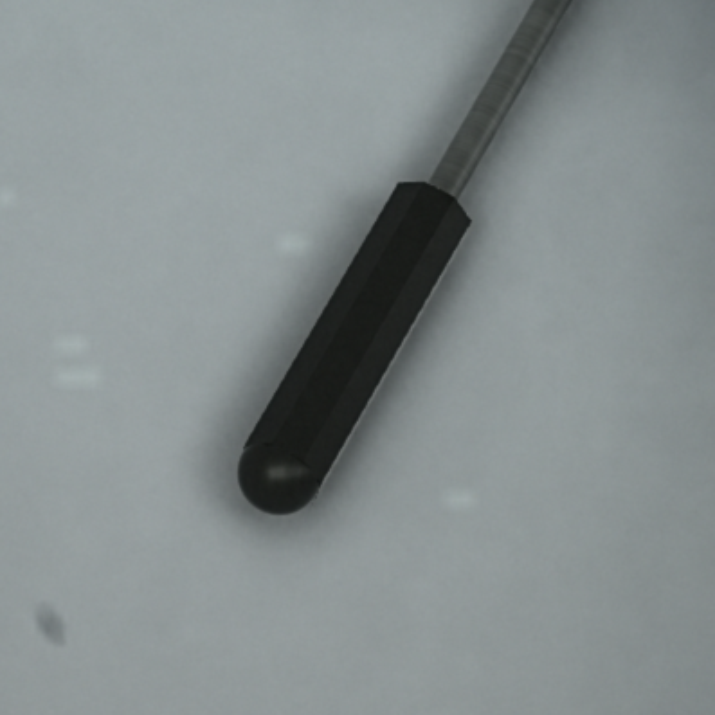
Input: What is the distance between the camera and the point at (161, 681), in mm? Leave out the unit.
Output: 667
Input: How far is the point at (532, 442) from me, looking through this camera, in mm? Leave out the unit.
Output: 698
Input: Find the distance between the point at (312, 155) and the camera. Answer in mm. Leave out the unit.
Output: 715
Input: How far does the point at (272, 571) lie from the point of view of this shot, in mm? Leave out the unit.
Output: 679
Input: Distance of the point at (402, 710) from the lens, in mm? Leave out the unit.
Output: 672
